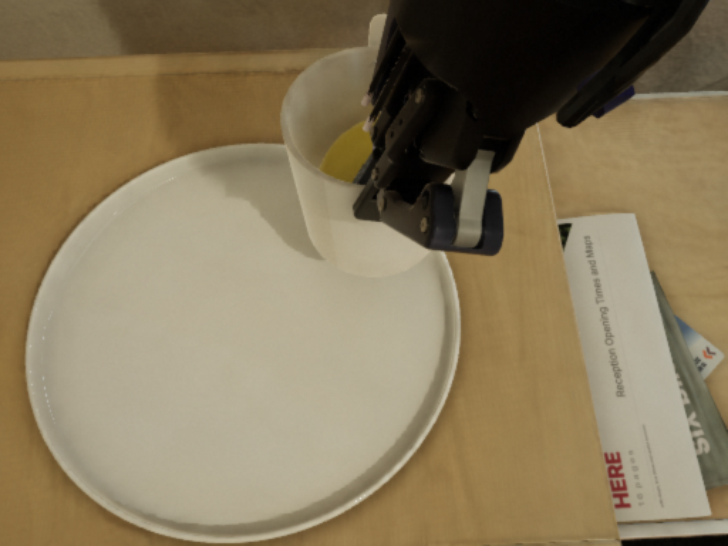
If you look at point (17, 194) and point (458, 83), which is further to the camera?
point (17, 194)

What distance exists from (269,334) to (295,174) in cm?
13.1

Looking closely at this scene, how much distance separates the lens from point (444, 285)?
456mm

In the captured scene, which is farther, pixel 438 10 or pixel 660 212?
pixel 660 212

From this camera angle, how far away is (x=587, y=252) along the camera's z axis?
512 mm

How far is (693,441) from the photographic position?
448mm

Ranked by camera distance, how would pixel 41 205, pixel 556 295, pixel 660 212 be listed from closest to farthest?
pixel 556 295 → pixel 41 205 → pixel 660 212

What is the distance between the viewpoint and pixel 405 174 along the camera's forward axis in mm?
283

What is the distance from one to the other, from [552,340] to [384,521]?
0.155 meters

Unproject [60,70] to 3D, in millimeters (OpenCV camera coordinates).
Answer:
(-242, -162, 556)

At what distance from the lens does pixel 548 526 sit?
1.296ft

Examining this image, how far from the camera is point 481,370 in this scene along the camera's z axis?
438 millimetres

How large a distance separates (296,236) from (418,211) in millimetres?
243

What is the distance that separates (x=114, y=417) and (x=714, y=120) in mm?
516

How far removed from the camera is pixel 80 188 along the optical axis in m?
0.504

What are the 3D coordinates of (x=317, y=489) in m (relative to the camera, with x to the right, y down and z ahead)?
(-0.027, 0.125, 0.400)

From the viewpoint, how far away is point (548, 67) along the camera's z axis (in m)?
0.192
